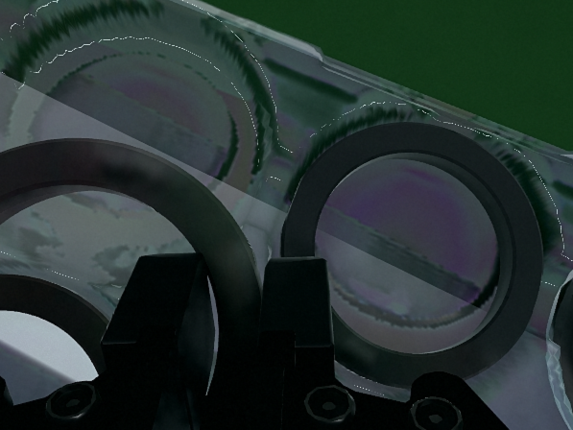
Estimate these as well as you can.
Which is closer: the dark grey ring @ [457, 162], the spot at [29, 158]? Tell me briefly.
Looks like the spot at [29, 158].
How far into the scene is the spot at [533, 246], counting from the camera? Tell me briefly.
Close to 131 millimetres.
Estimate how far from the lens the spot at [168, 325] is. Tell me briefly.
Maybe 70 millimetres.
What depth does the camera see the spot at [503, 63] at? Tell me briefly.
155 millimetres.
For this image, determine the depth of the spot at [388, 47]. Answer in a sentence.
The depth is 154 millimetres.
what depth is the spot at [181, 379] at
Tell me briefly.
Roughly 71 millimetres.
